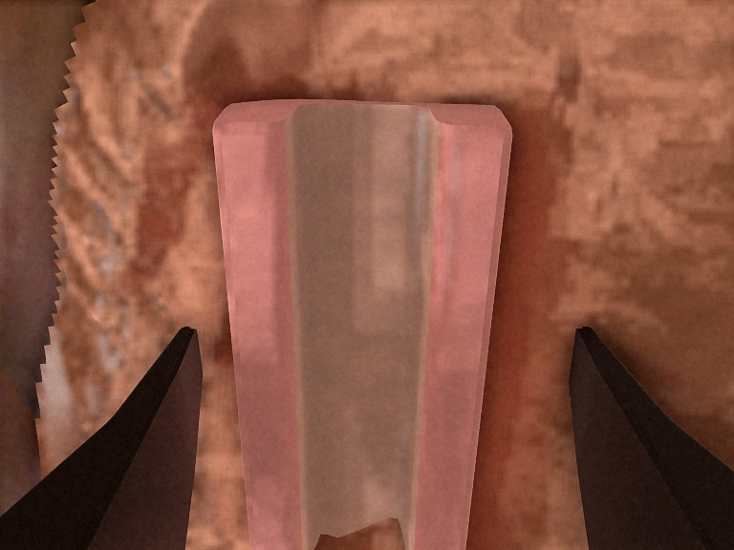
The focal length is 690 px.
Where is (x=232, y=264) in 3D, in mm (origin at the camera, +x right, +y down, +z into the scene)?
(-22, -2, 113)

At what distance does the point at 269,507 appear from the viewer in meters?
0.138

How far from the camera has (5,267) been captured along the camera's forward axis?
0.138 meters

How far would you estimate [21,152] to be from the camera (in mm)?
126

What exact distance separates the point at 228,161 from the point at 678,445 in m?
0.080

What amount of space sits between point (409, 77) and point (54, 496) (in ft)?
0.269

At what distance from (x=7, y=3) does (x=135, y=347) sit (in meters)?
0.066

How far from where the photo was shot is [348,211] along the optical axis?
0.401 ft

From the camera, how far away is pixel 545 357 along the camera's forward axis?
137mm

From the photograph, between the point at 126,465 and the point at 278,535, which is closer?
the point at 126,465

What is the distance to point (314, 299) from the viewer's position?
130 millimetres

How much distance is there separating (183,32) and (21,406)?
3.86 inches

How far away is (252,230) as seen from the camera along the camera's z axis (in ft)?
0.361

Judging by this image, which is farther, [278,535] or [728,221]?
[278,535]

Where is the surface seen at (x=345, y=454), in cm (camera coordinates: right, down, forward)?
(-0.5, 3.8, 14.8)

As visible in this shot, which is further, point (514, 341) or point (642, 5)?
point (514, 341)

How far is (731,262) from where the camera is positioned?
122mm
